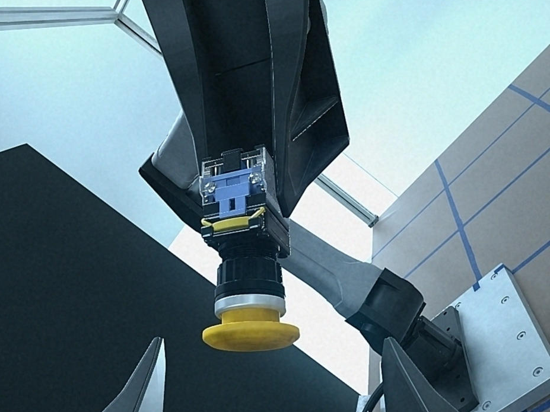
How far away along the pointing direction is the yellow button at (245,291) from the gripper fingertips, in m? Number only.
0.027

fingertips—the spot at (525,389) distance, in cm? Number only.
44.5

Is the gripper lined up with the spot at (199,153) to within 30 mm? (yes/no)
no

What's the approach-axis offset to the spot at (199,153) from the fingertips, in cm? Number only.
8.2

